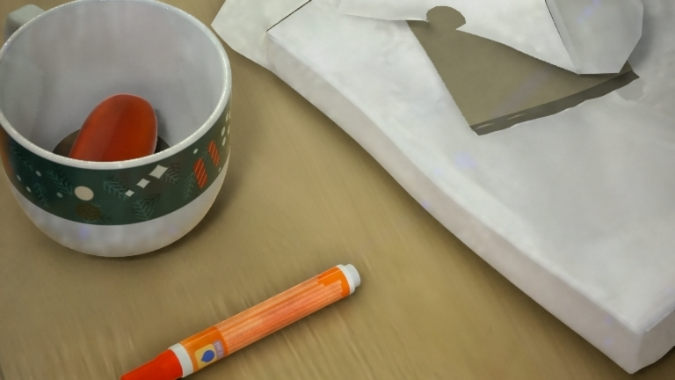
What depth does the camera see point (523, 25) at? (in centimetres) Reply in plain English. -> About 109.1 cm from the camera.
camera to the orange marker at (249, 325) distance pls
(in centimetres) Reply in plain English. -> Depth: 100.3 cm.
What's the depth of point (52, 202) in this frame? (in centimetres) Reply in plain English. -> Looks like 100.0 cm.
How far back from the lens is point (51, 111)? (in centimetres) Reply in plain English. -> I'd estimate 107.8 cm.
